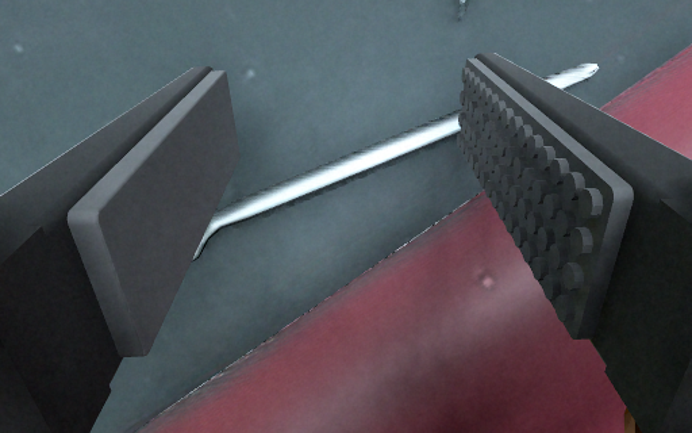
Q1. Please tell me the depth of the surface at x=649, y=119 as seen from the camera. (Unit: mm) Digits only.
A1. 113

Q2. Find the real distance, not the image one, between the surface at x=72, y=310 and the surface at x=487, y=94. (Unit: mm) Digits only.
A2. 71

Q3. how far is it the surface at x=465, y=348 to the surface at x=649, y=119
(Unit: mm) Digits only.
A3. 70

